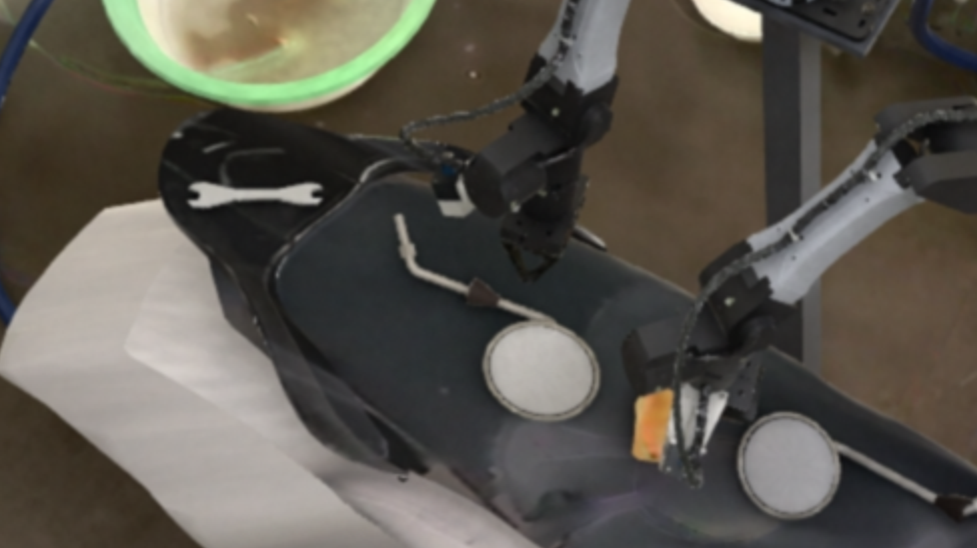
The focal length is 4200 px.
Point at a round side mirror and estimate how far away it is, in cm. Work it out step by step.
Location: (555, 385)
Edge pixels: (486, 347), (598, 389)
Size in pixels = √((598 - 486)² + (389 - 347)²) = 120 px
Actual size ≈ 11.9 cm
Depth = focal length · actual size / size in pixels = 4200 · 11.9 / 120 = 416.5 cm
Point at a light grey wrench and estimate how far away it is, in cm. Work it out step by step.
Location: (297, 195)
Edge pixels: (200, 195), (310, 195)
Size in pixels = 310 - 200 = 110 px
Actual size ≈ 11.3 cm
Depth = focal length · actual size / size in pixels = 4200 · 11.3 / 110 = 431.5 cm
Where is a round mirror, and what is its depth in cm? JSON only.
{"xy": [787, 451], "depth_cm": 419.1}
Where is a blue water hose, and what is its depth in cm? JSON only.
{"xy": [19, 33], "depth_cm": 533.1}
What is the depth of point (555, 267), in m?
4.328
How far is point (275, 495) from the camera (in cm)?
434.7
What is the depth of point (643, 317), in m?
4.291
